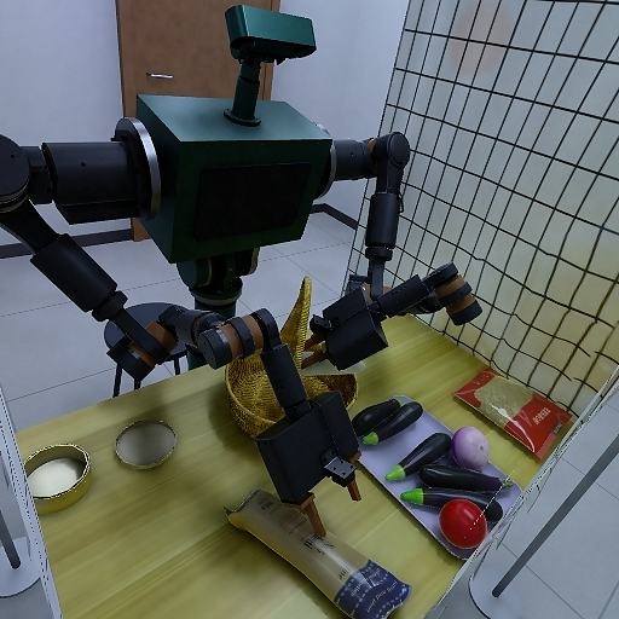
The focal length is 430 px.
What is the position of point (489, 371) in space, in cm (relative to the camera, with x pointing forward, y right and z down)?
(105.6, 43.8, 15.2)

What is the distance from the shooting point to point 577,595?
4.593 ft

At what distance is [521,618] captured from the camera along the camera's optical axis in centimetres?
131.4

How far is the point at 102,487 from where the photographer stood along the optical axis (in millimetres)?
673

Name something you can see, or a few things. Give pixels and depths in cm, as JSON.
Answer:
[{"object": "red pasta bag", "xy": [521, 403], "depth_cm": 93.9}, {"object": "red tomato", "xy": [461, 516], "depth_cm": 65.1}, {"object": "long food package", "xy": [360, 585], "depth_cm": 56.7}, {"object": "purple onion", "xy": [472, 453], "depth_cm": 78.0}, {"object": "tin lid", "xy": [138, 446], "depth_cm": 74.1}, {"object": "dark eggplant", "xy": [374, 415], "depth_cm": 83.0}]

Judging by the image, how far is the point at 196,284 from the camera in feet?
3.083

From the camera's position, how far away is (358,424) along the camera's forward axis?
81.7 centimetres

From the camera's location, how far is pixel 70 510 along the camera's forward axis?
63.6 cm

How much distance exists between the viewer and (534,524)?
1.595m

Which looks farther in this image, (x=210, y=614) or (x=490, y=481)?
(x=490, y=481)

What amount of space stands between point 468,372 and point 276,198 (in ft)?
2.065

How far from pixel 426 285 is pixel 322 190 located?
1.182ft

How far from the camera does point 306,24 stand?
684 mm

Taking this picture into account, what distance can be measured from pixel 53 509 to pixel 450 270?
69.3cm

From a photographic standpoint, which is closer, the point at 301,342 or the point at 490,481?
the point at 301,342

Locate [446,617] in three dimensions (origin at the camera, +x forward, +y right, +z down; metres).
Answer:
(1.284, 0.407, 0.913)

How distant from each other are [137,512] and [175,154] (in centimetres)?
55.0

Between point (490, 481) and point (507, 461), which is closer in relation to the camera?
point (490, 481)
